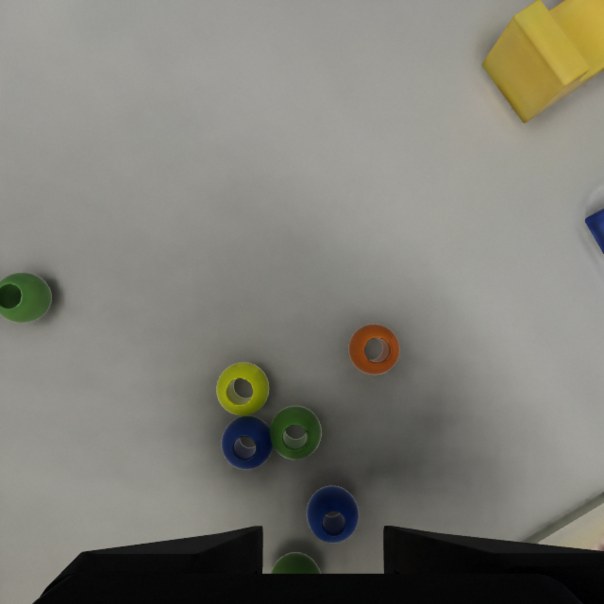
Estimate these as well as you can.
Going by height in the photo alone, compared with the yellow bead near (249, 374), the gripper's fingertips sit lower.
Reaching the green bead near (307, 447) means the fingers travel 0.005m left, 0.025m up and 0.019m forward.
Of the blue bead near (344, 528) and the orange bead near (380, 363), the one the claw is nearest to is the blue bead.
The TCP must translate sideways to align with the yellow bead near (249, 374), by 0.025m left.
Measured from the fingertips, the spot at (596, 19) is 0.212m away.
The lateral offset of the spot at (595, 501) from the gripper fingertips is 0.104m right.
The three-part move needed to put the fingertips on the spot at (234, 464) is 0.030m left, 0.018m up and 0.022m forward.
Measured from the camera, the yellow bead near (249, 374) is 0.152m away.
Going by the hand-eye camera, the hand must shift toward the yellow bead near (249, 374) up.
